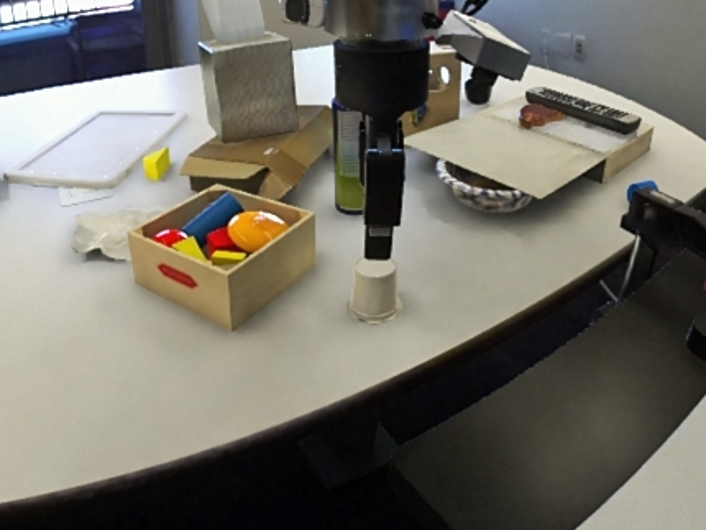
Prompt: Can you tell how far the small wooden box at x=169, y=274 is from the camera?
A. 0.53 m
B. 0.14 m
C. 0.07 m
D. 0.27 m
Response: A

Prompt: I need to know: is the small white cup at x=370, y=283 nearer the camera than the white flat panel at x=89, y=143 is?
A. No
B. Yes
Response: B

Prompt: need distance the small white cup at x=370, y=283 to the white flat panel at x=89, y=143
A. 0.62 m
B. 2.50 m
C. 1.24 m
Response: A

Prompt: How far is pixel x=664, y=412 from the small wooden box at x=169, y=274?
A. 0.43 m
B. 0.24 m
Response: A

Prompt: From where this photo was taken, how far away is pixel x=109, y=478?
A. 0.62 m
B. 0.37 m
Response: B

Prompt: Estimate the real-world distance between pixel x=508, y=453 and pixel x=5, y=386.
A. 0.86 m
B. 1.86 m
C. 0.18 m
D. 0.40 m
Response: D

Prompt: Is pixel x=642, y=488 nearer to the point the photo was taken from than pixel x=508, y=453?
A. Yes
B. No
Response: A

